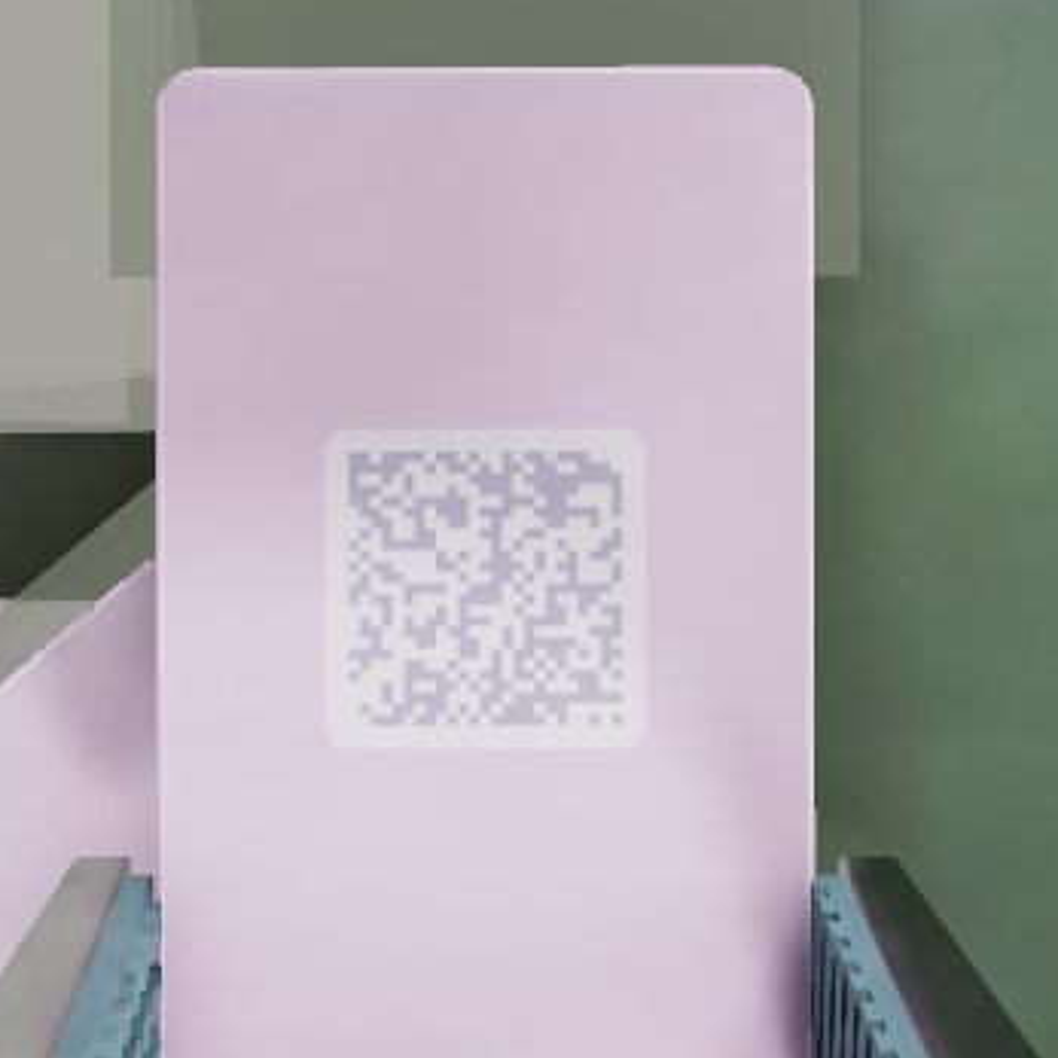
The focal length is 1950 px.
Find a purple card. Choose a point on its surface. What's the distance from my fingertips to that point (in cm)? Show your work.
Where the fingertips would meet: at (485, 984), depth ≈ 16.5 cm
Purple card: at (440, 879), depth ≈ 16.0 cm
Ahead = object depth - fingertip depth = 16.0 - 16.5 = -0.5 cm
Right of the fingertips ≈ -0.4 cm
Down from the fingertips ≈ -1.0 cm
Total distance = √(ahead² + right² + down²) = √((-0.5)² + (-0.4)² + (-1.0)²) = 1.2 cm
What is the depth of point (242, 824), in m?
0.160
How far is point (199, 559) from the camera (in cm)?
16.0
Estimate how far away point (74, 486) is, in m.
0.221
